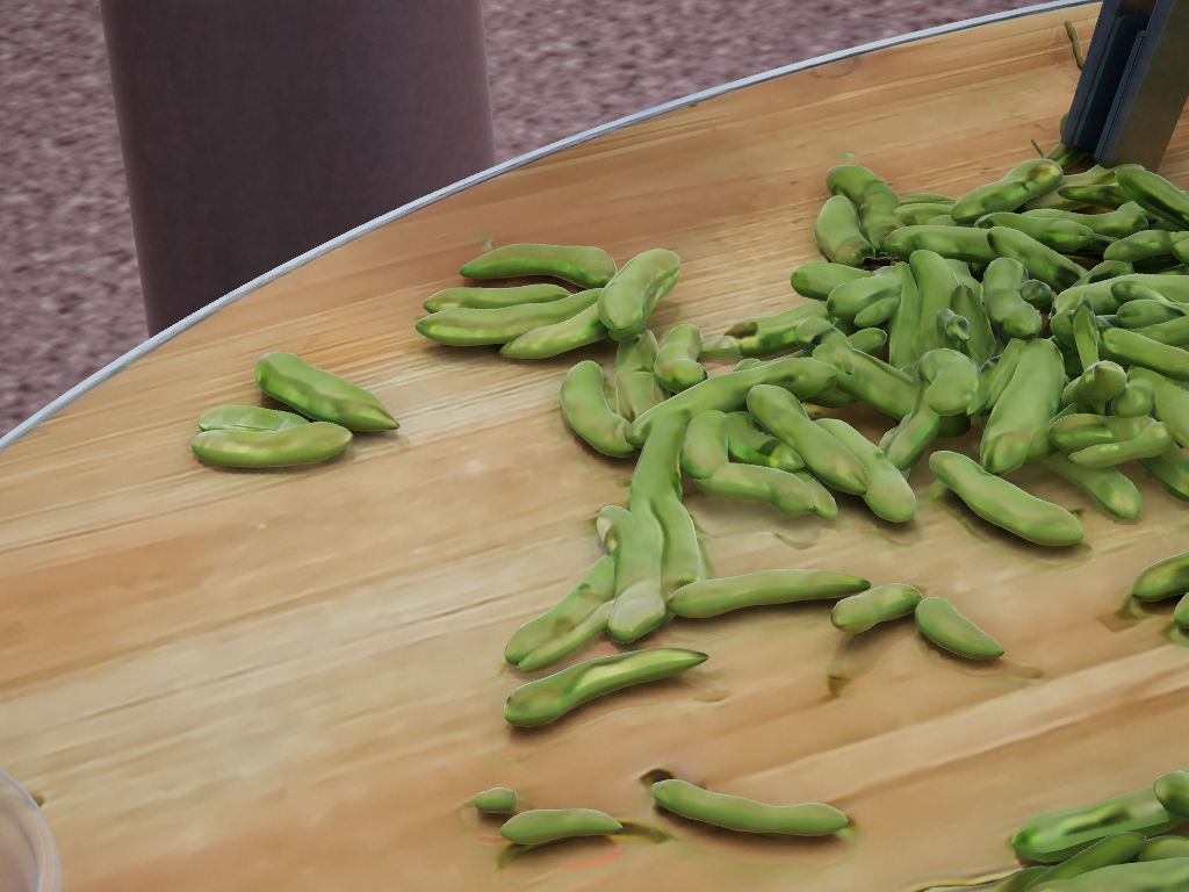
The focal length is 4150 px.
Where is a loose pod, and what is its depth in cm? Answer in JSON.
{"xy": [776, 580], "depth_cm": 111.1}
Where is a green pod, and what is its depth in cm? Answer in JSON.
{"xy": [301, 440], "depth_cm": 118.8}
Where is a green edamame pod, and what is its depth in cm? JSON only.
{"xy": [1046, 173], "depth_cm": 127.2}
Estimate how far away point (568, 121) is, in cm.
295.6
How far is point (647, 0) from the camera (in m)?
3.11
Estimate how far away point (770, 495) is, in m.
1.15
